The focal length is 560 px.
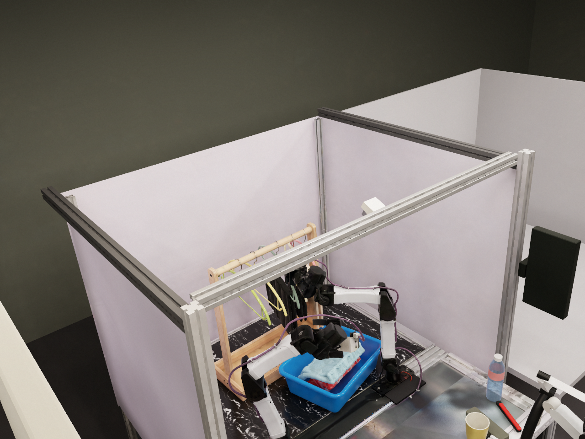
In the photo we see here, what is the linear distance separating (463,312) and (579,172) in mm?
1367

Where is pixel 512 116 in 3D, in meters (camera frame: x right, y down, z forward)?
(1.333, -0.626, 3.402)

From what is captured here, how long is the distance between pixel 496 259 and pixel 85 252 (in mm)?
1553

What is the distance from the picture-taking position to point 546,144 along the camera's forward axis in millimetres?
3286

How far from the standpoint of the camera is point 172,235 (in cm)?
242.4

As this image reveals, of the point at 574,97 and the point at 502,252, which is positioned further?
the point at 574,97

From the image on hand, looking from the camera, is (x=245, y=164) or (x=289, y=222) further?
(x=289, y=222)

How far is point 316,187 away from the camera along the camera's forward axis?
289.3cm

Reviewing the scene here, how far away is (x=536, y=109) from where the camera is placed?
128.48 inches

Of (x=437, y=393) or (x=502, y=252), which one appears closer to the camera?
(x=502, y=252)

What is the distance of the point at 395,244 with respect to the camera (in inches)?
102.60

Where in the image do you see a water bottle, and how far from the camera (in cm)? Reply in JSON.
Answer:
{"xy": [495, 375], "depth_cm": 217.4}

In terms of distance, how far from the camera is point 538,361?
244.6 centimetres

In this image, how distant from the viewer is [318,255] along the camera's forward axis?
1462 mm

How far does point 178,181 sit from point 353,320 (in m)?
1.11

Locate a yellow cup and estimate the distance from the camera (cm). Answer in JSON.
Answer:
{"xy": [476, 427], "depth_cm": 209.0}

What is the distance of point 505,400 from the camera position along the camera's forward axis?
2.25 meters

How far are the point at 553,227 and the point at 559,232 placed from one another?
0.04 metres

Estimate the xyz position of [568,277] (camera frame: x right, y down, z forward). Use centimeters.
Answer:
(97.0, 20.5, 197.0)
